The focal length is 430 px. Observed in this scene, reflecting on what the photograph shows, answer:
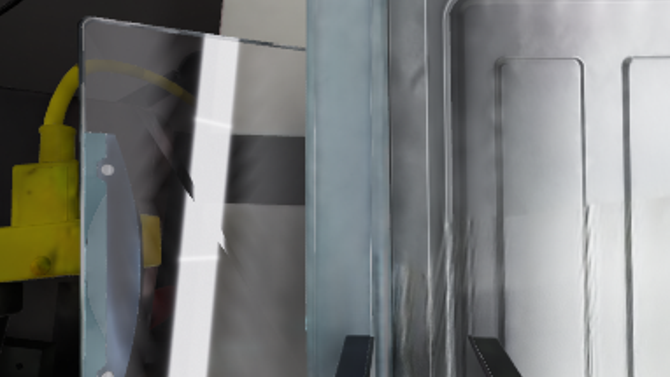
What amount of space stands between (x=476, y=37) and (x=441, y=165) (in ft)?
0.120

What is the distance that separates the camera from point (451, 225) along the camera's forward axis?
11.4 centimetres

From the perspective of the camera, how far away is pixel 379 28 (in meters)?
0.108

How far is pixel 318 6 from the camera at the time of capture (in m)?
0.110

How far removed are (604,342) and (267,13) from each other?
0.295 m

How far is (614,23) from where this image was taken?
0.105 meters

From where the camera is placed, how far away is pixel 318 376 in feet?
0.371

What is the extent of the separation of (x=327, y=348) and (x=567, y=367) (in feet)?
0.213

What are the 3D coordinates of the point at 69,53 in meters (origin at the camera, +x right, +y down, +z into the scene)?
(-0.643, -0.338, 1.168)

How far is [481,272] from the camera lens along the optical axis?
113 millimetres

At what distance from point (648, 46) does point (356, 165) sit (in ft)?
0.282

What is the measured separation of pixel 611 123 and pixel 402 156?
5.9 cm

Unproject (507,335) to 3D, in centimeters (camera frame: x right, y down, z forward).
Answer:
(4.8, 4.0, 11.2)

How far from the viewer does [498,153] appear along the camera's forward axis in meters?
0.111

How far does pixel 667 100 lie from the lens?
0.103 m

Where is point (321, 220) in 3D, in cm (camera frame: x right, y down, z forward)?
(-0.2, 0.8, 11.2)

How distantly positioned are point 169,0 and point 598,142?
3.993 feet

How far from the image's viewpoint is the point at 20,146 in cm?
32.0
